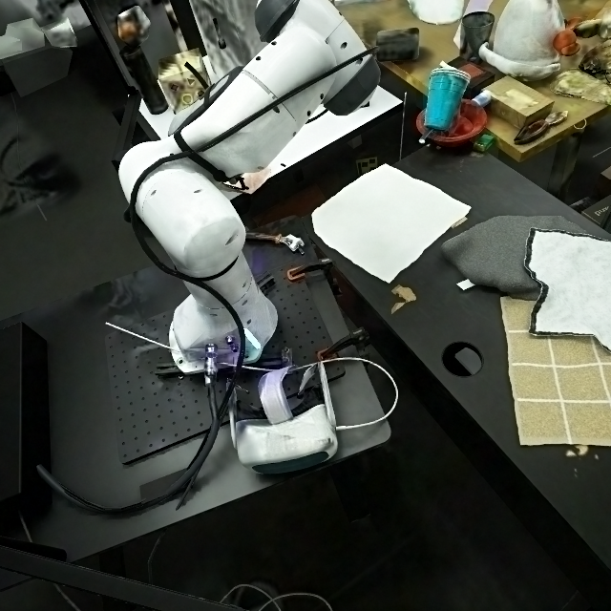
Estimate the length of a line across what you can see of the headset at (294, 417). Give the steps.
Actual span ≈ 18.0 cm
Edge pixels: (231, 431), (333, 409)
Span in pixels = √((333 − 231)² + (431 − 409)²) = 104 px
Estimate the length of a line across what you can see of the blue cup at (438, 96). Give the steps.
Actual span ≈ 7.7 cm
Edge pixels: (428, 92), (458, 105)
Span in pixels = √((458 − 428)² + (105 − 92)²) = 33 px
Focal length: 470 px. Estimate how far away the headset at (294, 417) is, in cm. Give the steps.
Distance from the camera = focal length × actual span ÷ span in pixels = 470 × 18.0 ÷ 104 = 81.3 cm
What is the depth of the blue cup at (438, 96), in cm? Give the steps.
Distance from the camera = focal length × actual span ÷ span in pixels = 470 × 7.7 ÷ 33 = 109.7 cm
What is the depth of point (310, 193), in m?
2.286
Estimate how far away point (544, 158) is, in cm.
215.4
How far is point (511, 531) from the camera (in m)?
1.374
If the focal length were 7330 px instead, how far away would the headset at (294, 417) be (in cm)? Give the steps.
Distance from the camera = focal length × actual span ÷ span in pixels = 7330 × 18.0 ÷ 104 = 1268.7 cm
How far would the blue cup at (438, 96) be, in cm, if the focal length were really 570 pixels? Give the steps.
Distance from the camera = focal length × actual span ÷ span in pixels = 570 × 7.7 ÷ 33 = 133.0 cm
